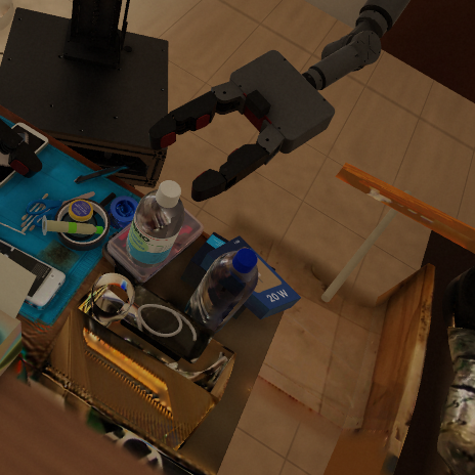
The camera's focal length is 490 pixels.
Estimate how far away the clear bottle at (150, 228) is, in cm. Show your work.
Physical size: about 7.1 cm
Endpoints: (132, 221), (175, 239)
Size in the image = sqrt((175 - 132)^2 + (239 - 221)^2) = 47 px
Depth = focal length * physical size / size in the image = 490 * 7.1 / 47 = 74.0 cm
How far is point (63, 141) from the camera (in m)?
1.435
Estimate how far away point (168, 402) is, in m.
0.698
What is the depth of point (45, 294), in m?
0.780
